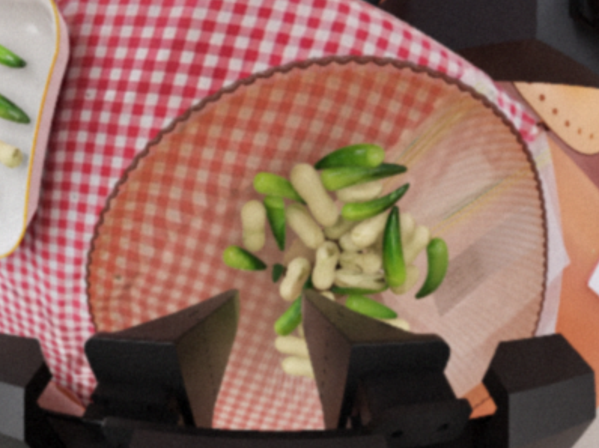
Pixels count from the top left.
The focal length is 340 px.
How far away from the viewer does the peanut located at (250, 239) sit, in inches?
Maybe 8.3 inches.

Sideways, where's the peanut located at (250, 239) compared to the fingertips, in inches?
Close to 0.6 inches to the left.

Measured only along the gripper's pointing direction, how far away from the fingertips is the pepper located at (396, 272), in inches?
Still 2.2 inches.

Tool tip moves 1 inch along its heading. Still short of point (330, 50) afterwards? (yes/no)
Yes

Is point (325, 278) less than 2.1 inches from where the fingers end? (yes/no)
No

